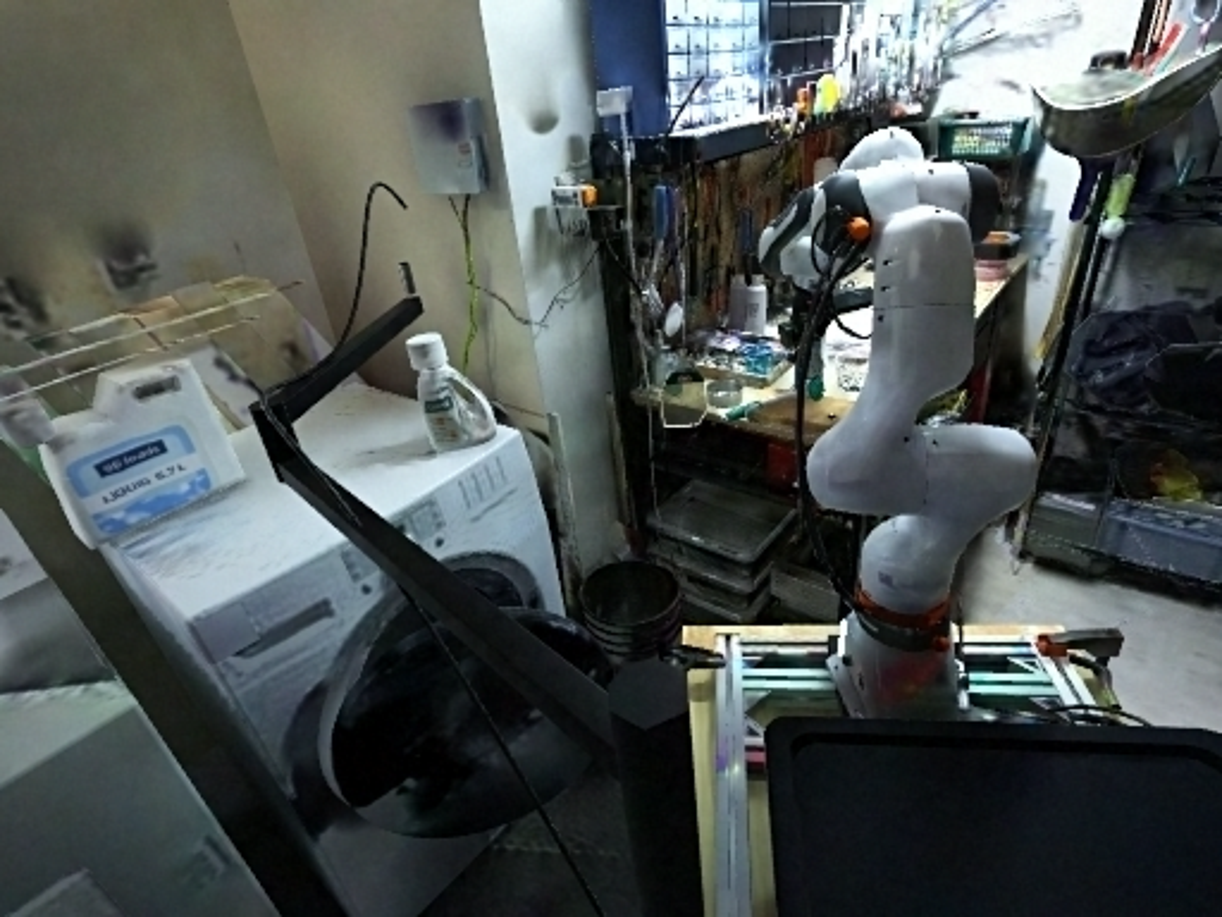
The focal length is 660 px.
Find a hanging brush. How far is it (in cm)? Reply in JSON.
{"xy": [671, 325], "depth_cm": 144.1}
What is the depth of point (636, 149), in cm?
134.1
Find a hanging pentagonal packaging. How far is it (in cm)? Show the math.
Pixel: (690, 395)
Opposite edges: (683, 356), (683, 427)
Size in pixels = 427 - 356 = 71 px
True size ≈ 16.1 cm
Distance from the camera = focal length × true size / size in pixels = 660 × 16.1 / 71 = 149.7 cm
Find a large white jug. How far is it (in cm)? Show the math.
Pixel: (91, 457)
Opposite edges: (95, 388), (154, 517)
Size in pixels = √((154 - 95)² + (517 - 388)²) = 142 px
True size ≈ 26.0 cm
Distance from the camera = focal length × true size / size in pixels = 660 × 26.0 / 142 = 120.8 cm
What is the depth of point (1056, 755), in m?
0.690
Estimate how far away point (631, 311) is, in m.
1.573
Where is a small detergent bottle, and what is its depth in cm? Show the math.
Pixel: (466, 431)
Opposite edges: (430, 334), (468, 448)
Size in pixels = √((468 - 430)² + (448 - 334)²) = 120 px
True size ≈ 23.5 cm
Distance from the camera = focal length × true size / size in pixels = 660 × 23.5 / 120 = 129.2 cm
